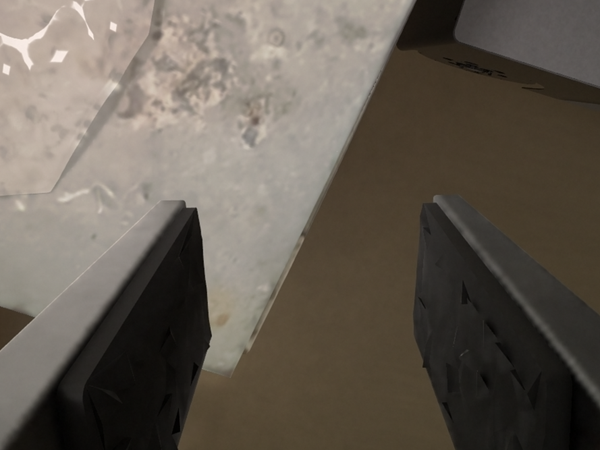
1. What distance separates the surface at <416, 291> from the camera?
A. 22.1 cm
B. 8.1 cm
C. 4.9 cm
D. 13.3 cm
B
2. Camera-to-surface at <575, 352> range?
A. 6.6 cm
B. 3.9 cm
B
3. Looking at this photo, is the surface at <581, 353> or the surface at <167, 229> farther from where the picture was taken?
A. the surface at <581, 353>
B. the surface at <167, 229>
B
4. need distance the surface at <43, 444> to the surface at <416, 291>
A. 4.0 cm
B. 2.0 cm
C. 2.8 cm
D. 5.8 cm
D
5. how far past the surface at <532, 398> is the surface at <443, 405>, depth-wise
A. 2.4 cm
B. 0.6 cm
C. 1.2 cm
A
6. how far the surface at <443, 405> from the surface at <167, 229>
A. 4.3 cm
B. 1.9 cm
A
